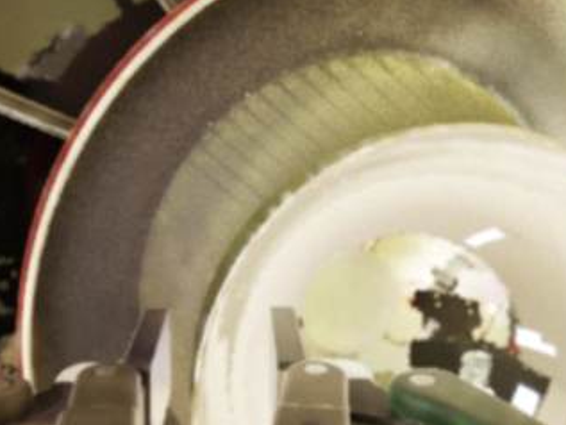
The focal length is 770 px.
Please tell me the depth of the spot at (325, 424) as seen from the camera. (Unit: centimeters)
around 11.4 cm
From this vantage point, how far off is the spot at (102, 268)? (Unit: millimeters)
around 208 mm
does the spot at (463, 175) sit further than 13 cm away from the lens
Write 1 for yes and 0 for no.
1
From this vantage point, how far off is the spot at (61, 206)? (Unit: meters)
around 0.187 m
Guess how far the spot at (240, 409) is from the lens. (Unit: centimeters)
around 21.2 cm
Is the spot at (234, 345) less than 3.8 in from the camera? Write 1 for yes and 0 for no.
0
